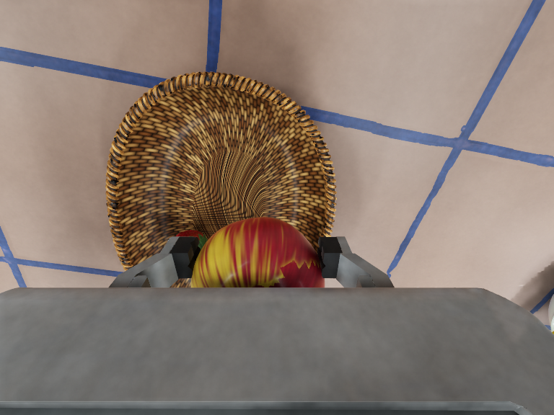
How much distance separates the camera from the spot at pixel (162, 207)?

26.4 centimeters

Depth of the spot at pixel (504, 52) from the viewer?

20.1 centimeters

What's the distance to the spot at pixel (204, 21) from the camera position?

19.1 centimeters

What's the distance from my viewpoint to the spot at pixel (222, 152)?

23.8 centimeters

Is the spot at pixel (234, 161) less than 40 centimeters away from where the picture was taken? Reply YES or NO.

YES

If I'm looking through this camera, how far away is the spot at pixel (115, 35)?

19.5 centimeters

